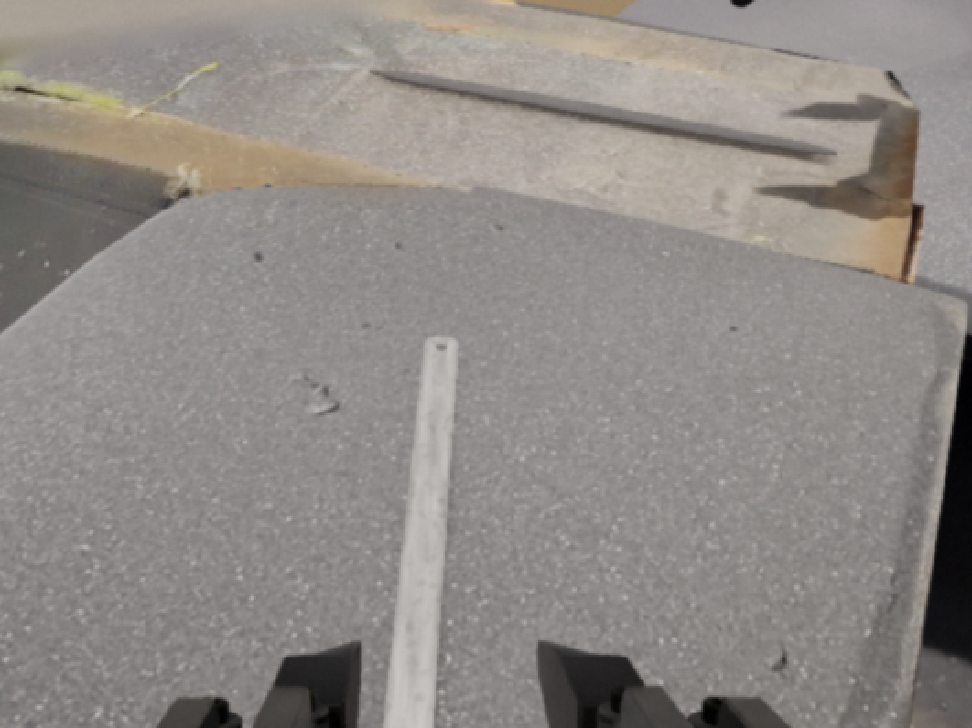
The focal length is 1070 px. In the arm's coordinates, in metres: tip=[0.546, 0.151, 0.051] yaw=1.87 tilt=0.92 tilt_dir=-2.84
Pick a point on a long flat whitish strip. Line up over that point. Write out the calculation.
Long flat whitish strip: pixel (412, 688)
Going straight down, the gripper lands: below the image
Gap right in the image ≈ -0.008 m
Gap up in the image ≈ 0.034 m
Image right, in the arm's axes = (cos(yaw), sin(yaw)) = (cos(1.87), sin(1.87)) = (-0.295, 0.956)
Image up, in the arm's axes = (-sin(yaw), cos(yaw)) = (-0.956, -0.295)
Move = gap right · image right + gap up · image up = -0.008 · (-0.295, 0.956) + 0.034 · (-0.956, -0.295) = (-0.030, -0.018) m
New position = tip + move = (0.546, 0.151) + (-0.030, -0.018) = (0.516, 0.133) m
Length of the move = √((-0.030)² + (-0.018)²) = 0.035 m
Lined up to begin with (within 0.02 m)? 0.035 ≥ 0.02, so no
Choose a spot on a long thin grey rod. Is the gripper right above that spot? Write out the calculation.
Long thin grey rod: pixel (663, 121)
Going straight down, the gripper lands: below the image
Gap right in the image ≈ 0.120 m
Gap up in the image ≈ 0.359 m
Image right, in the arm's axes = (cos(yaw), sin(yaw)) = (cos(1.87), sin(1.87)) = (-0.295, 0.956)
Image up, in the arm's axes = (-sin(yaw), cos(yaw)) = (-0.956, -0.295)
Move = gap right · image right + gap up · image up = 0.120 · (-0.295, 0.956) + 0.359 · (-0.956, -0.295) = (-0.379, 0.009) m
New position = tip + move = (0.546, 0.151) + (-0.379, 0.009) = (0.167, 0.160) m
Length of the move = √((-0.379)² + 0.009²) = 0.379 m
Lined up (within 0.02 m)? 0.379 ≥ 0.02, so no
